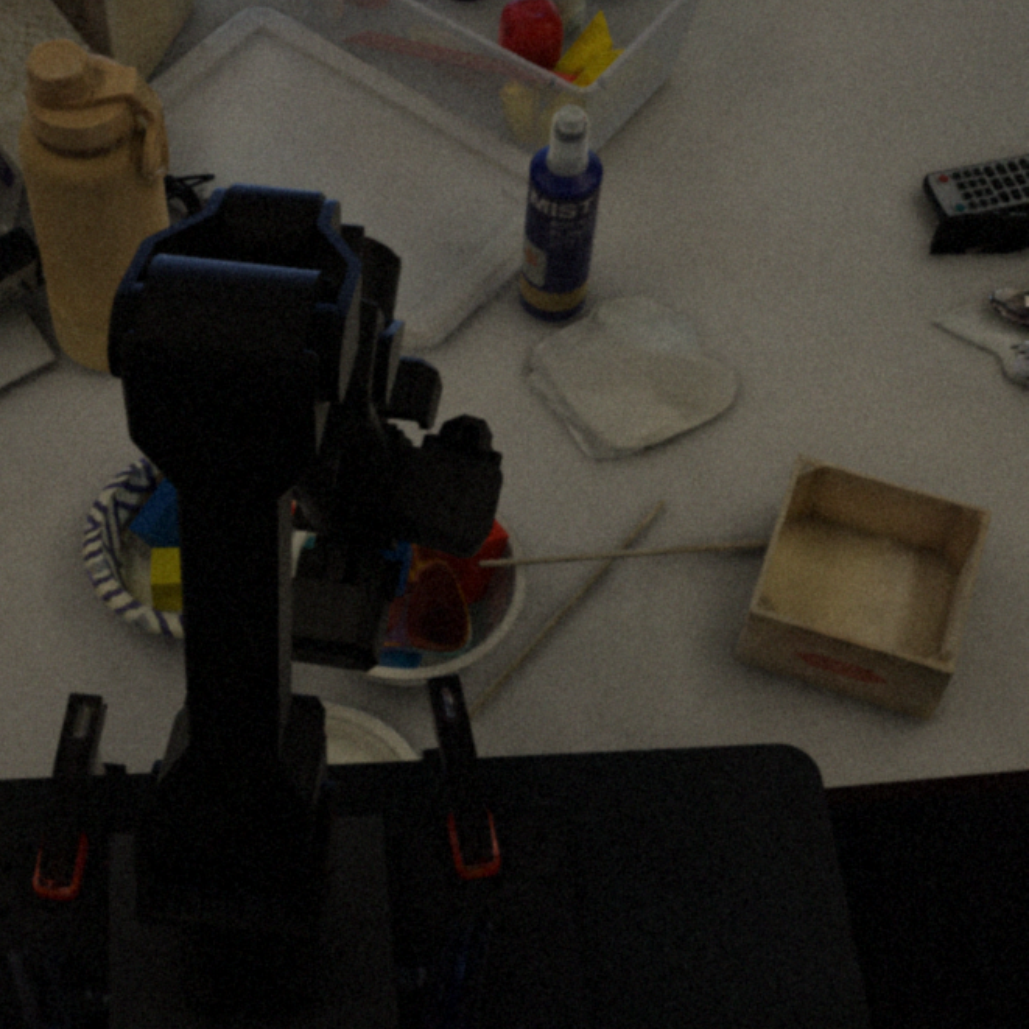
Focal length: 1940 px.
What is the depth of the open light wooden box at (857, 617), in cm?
129.0
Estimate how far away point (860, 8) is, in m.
1.633
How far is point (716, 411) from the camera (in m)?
1.381
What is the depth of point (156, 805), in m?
0.841
